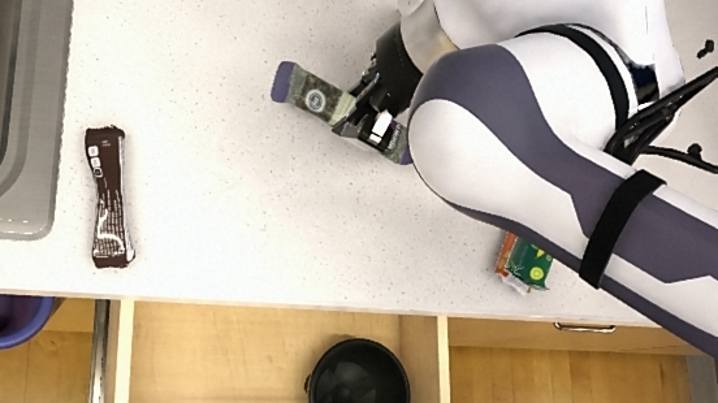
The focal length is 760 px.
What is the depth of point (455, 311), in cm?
79.1
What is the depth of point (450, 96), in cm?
41.3
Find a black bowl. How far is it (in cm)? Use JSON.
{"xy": [341, 395], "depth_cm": 87.9}
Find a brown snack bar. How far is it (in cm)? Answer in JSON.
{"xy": [111, 148], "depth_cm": 66.2}
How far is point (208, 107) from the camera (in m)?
0.735
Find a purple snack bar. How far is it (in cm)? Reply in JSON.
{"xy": [308, 96], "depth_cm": 71.5}
